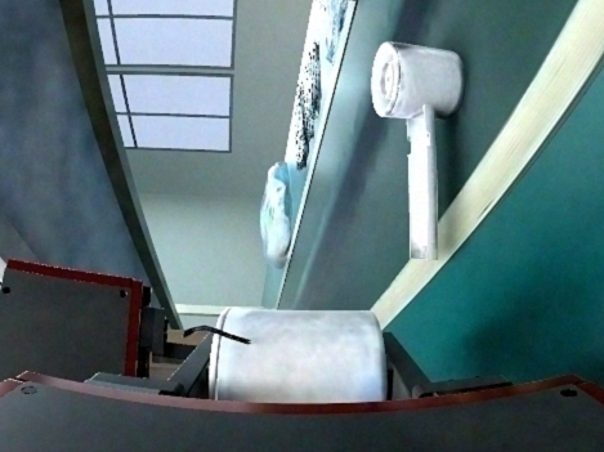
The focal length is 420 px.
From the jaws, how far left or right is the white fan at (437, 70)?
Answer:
Right: 9.5 centimeters
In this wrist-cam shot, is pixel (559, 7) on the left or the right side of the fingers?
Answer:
Right
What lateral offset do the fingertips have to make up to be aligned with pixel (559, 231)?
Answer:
Right: 13.0 centimeters
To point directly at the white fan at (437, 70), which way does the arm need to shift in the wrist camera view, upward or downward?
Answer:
Up
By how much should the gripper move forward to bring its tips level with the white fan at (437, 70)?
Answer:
11.0 centimeters
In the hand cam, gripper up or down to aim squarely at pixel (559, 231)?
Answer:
Up
